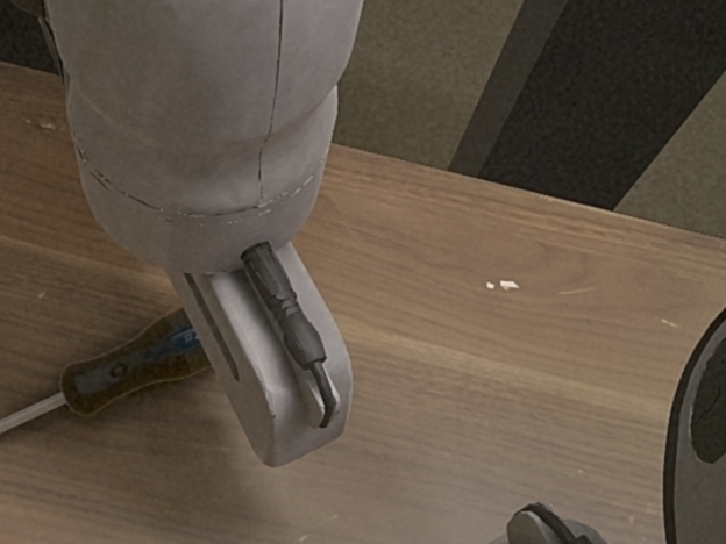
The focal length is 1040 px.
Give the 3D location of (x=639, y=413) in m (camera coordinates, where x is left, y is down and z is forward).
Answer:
(-0.146, 0.075, 0.568)

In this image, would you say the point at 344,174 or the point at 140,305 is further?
the point at 344,174

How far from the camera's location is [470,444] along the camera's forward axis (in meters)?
0.547

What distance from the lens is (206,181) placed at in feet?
1.008

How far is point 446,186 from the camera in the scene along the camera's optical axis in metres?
0.607

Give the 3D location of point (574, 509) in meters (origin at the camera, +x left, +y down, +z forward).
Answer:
(-0.107, 0.121, 0.542)

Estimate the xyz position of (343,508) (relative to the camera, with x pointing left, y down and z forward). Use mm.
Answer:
(10, 118, 524)

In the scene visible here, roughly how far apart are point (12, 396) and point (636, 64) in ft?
1.861

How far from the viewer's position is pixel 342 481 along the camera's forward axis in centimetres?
52.9

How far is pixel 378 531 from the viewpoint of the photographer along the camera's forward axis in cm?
52.2

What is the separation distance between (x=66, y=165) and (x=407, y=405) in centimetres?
23.2

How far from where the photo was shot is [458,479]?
1.768 feet

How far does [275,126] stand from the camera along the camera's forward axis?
28.3 cm

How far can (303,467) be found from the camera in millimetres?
529

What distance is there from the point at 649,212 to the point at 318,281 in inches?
46.53

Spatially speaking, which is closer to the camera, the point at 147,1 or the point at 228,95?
the point at 147,1

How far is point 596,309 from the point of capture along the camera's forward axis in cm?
59.0

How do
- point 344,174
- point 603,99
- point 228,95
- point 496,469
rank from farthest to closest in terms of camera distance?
point 603,99, point 344,174, point 496,469, point 228,95

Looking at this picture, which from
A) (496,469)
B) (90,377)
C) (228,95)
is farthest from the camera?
(496,469)

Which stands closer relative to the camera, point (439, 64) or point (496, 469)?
point (496, 469)

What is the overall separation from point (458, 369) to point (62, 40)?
0.340 metres

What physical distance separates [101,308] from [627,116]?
21.41 inches

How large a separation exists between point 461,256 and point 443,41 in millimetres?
1201
